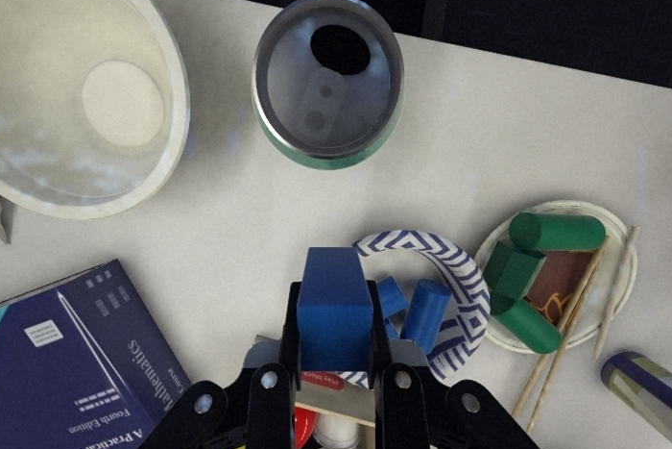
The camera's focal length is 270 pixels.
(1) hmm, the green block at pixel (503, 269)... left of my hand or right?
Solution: right
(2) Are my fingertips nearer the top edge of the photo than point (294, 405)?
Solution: yes
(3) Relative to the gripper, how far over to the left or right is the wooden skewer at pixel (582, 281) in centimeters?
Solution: 20.9 right
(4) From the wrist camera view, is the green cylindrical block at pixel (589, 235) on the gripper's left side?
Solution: no
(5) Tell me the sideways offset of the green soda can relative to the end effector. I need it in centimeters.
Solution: 0.5 left
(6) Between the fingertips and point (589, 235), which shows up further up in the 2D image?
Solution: point (589, 235)
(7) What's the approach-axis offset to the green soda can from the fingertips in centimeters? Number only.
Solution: 2.3
